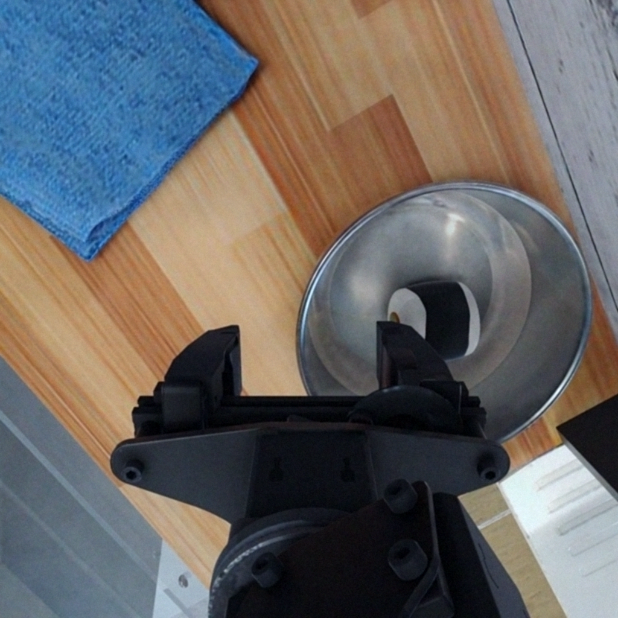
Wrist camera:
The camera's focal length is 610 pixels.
1. Distance of the spot at pixel (207, 26) from the lens? Use cm. Just the number.
22.6
2. Distance of the spot at pixel (537, 406) from the lens? Use cm. Just the number.
25.7
3. Distance of the spot at pixel (456, 509) from the lens? Use cm. Just the number.
9.9
4. Distance of the spot at pixel (137, 254) from the lens? Use cm. Just the number.
25.9
5. Distance of the spot at pixel (580, 566) from the lens? Use cm. Just the number.
35.7
6. Distance of the spot at pixel (454, 544) from the lens? Use cm. Just the number.
9.1
7. Estimate how far from the lens the spot at pixel (213, 163) is. Use cm. Just the number.
25.0
